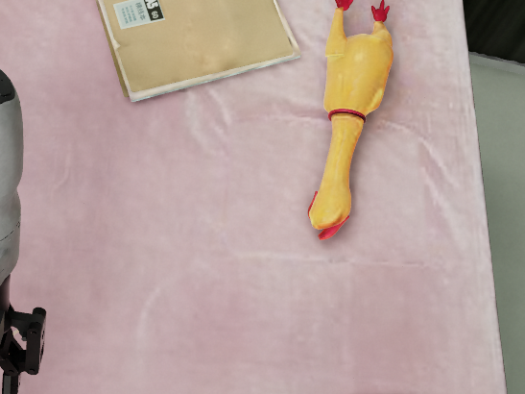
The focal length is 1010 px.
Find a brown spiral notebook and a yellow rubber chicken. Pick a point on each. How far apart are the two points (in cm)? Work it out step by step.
Brown spiral notebook: at (150, 61), depth ≈ 122.5 cm
Yellow rubber chicken: at (346, 60), depth ≈ 118.6 cm
Difference in the image plane ≈ 22.9 cm
Depth difference = 122.5 − 118.6 = 3.9 cm
Total distance = √(difference in the image plane² + depth difference²) = √(22.9² + 3.9²) = 23.2 cm
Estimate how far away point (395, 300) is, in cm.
111.1
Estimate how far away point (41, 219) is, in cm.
114.6
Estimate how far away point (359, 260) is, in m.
1.130
